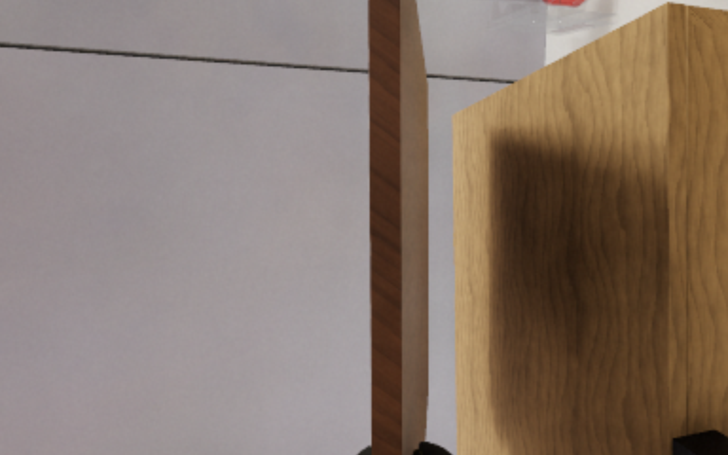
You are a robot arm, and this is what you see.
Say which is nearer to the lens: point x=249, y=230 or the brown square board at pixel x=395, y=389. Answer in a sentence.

The closer one is the brown square board at pixel x=395, y=389.

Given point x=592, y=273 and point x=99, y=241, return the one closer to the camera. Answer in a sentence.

Point x=592, y=273 is closer to the camera.

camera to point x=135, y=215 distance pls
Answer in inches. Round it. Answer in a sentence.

That's 15 in.

